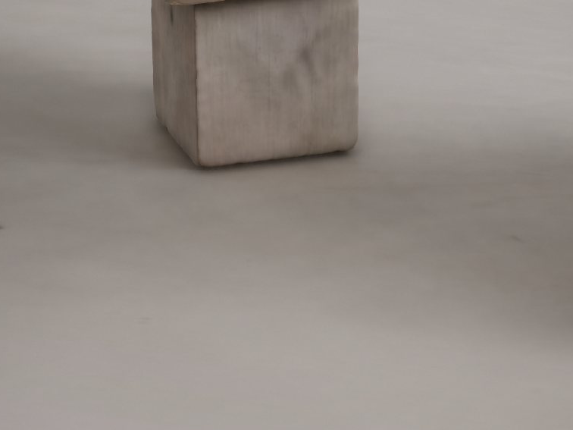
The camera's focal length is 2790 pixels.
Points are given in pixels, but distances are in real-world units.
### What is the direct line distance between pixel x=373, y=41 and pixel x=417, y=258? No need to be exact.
14 centimetres

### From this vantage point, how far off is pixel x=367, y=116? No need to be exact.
66 centimetres

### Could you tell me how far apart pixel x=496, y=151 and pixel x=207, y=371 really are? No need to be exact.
13 centimetres

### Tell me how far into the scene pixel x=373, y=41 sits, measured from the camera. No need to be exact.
71 centimetres

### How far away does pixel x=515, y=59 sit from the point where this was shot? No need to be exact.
70 centimetres

